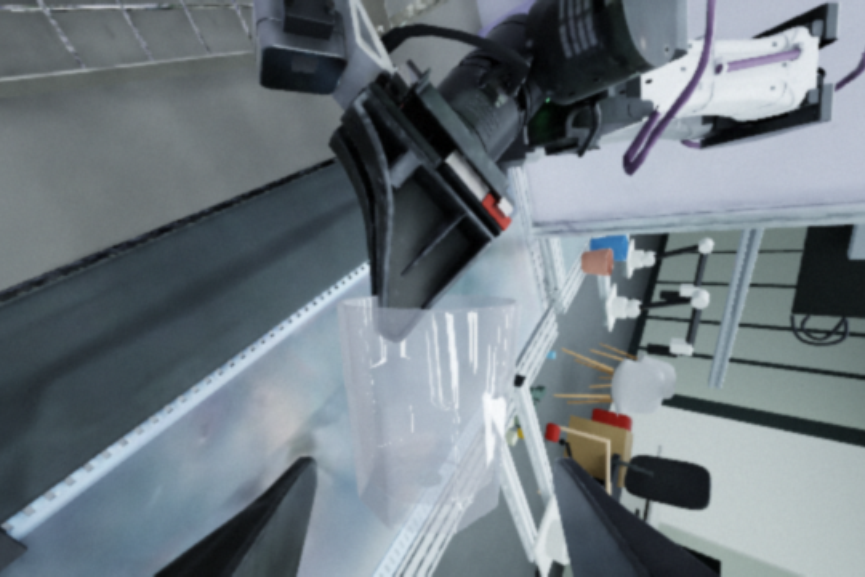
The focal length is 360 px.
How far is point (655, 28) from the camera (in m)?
0.166
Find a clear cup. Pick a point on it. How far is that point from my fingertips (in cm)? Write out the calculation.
Where the fingertips would meet: pixel (436, 490), depth ≈ 13.7 cm
Clear cup: pixel (446, 412), depth ≈ 13.4 cm
Ahead = object depth − fingertip depth = 13.4 − 13.7 = -0.3 cm
Right of the fingertips ≈ 0.4 cm
Down from the fingertips ≈ -3.1 cm
Distance = √(ahead² + right² + down²) = √((-0.3)² + 0.4² + (-3.1)²) = 3.1 cm
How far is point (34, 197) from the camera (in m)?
0.227
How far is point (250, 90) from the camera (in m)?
0.326
